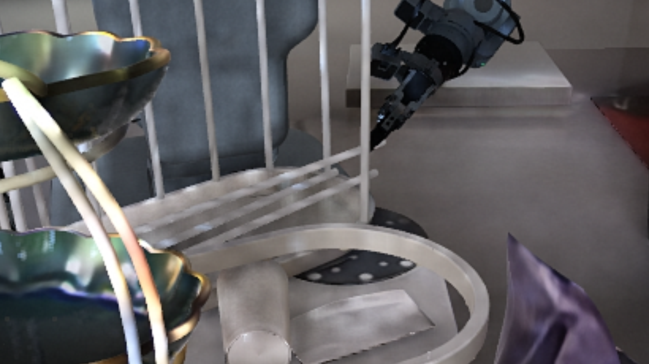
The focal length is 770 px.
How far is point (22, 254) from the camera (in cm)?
48.0
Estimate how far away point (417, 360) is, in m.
0.567
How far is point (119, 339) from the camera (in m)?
0.421
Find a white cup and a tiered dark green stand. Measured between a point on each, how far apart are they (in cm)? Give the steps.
White cup: at (247, 341), depth ≈ 67.6 cm
Tiered dark green stand: at (45, 130), depth ≈ 26.4 cm
Gap across the image ≈ 13.6 cm
Depth gap = 67.6 - 26.4 = 41.2 cm
Total distance = √(gap across the image² + depth gap²) = √(13.6² + 41.2²) = 43.4 cm
